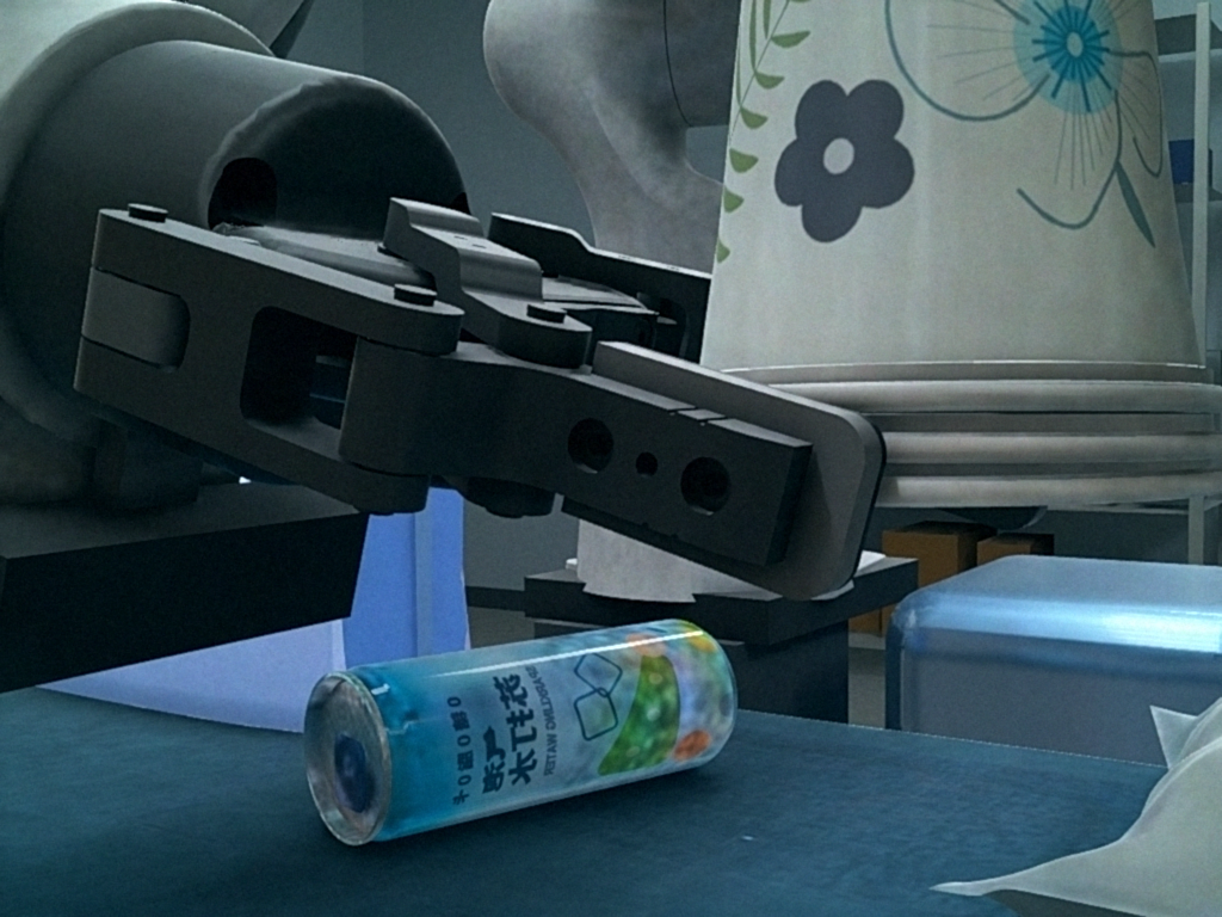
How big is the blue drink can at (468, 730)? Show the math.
Real size: about 15.1 cm
Endpoints: (305, 767), (732, 672)
Size in the image = sqrt((732 - 305)^2 + (767 - 672)^2) = 437 px
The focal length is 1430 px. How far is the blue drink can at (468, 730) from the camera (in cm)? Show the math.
Depth = focal length * real size / size in the image = 1430 * 15.1 / 437 = 49.4 cm
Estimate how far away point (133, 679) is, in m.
0.63
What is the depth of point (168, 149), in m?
0.23
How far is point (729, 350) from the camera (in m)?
0.18
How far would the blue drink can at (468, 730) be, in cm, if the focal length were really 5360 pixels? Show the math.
Depth = focal length * real size / size in the image = 5360 * 15.1 / 437 = 185.2 cm
